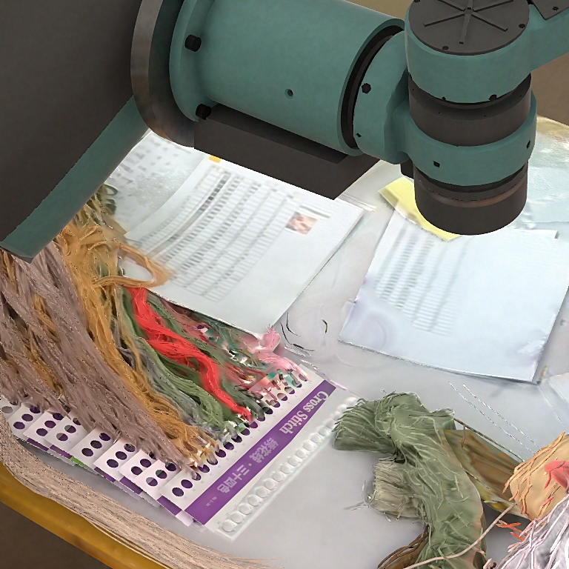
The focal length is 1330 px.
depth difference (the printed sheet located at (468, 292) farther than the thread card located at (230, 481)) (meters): 0.27
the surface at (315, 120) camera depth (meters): 0.85
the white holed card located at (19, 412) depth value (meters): 1.27
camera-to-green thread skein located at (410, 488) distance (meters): 1.20
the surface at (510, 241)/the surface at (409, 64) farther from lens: surface at (510, 241)
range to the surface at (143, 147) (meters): 1.66
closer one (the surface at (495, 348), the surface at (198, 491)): surface at (198, 491)
